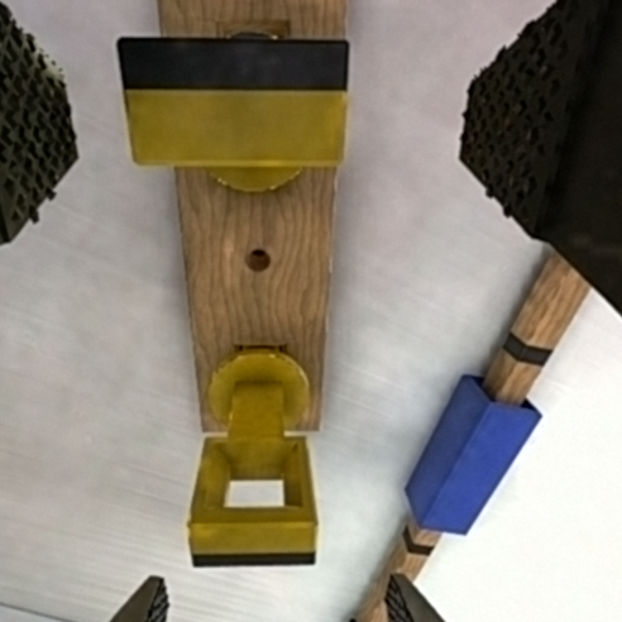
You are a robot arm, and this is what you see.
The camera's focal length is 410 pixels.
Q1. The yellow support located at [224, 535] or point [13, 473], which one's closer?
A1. the yellow support located at [224, 535]

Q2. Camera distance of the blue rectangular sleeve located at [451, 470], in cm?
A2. 23.0 cm

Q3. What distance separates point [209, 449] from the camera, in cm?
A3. 13.1 cm

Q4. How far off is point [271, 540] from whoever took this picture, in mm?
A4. 108 mm

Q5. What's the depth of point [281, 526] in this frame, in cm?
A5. 10.7 cm

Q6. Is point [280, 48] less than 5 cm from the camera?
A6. no

